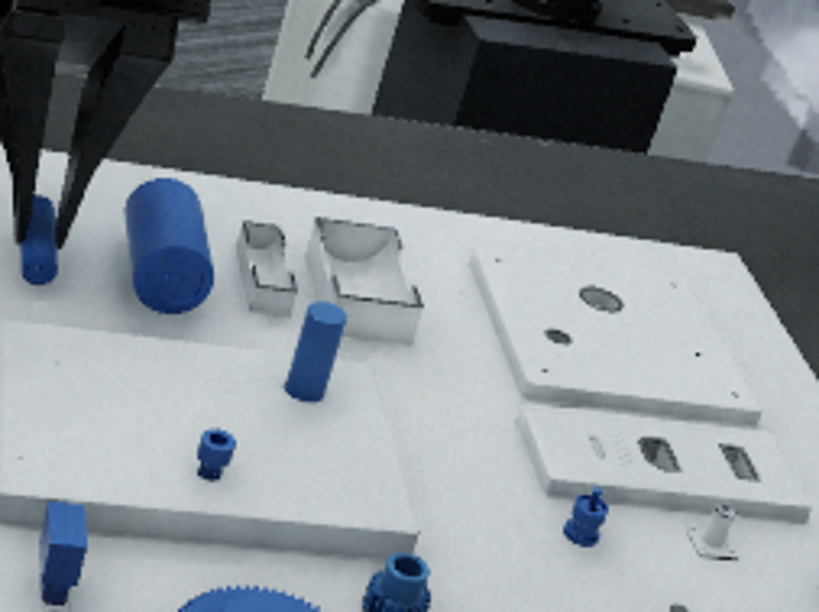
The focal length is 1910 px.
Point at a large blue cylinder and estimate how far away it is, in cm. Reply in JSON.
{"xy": [176, 228], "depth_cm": 78.9}
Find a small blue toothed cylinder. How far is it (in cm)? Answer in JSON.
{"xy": [386, 590], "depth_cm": 65.1}
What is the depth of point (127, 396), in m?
0.708
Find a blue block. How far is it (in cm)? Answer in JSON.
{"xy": [56, 584], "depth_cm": 61.2}
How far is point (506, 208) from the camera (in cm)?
97.8
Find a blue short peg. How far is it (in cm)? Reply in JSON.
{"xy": [312, 377], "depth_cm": 73.3}
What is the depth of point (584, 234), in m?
0.962
